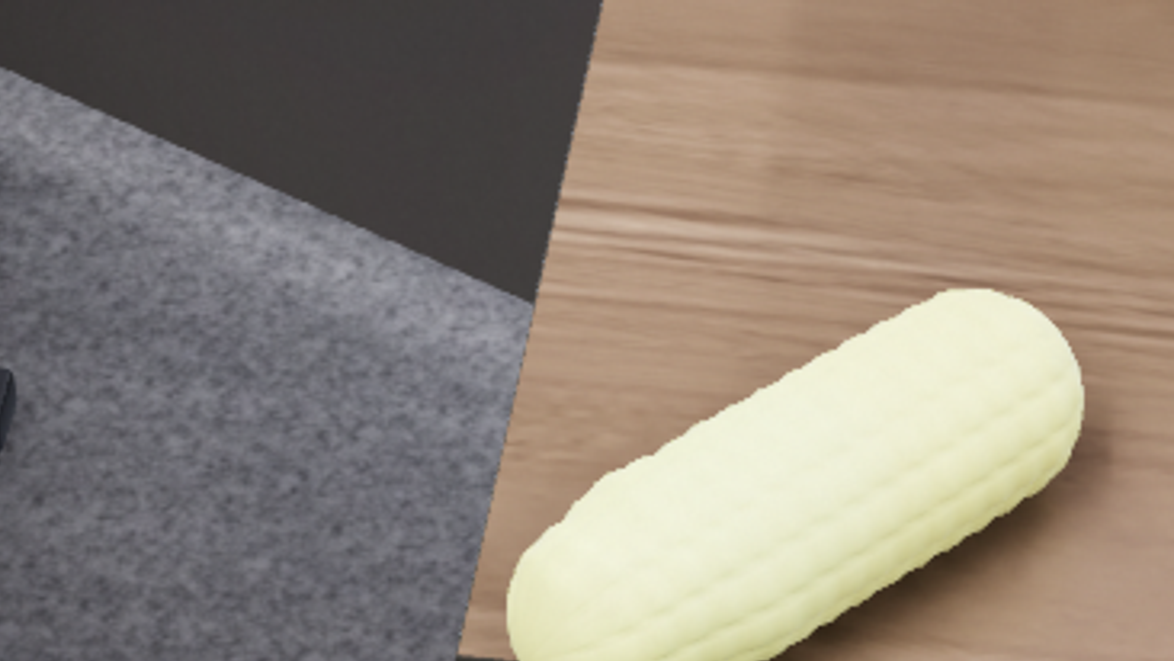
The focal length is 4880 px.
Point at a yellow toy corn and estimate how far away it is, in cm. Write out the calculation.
Location: (668, 569)
Endpoints: (739, 404), (851, 605)
Size in the image = √((851 − 739)² + (605 − 404)²) = 230 px
Real size ≈ 3.3 cm
Depth = focal length × real size / size in the image = 4880 × 3.3 / 230 = 70.0 cm
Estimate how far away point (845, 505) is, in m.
0.686
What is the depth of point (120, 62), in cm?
175.6
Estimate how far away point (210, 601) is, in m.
1.677
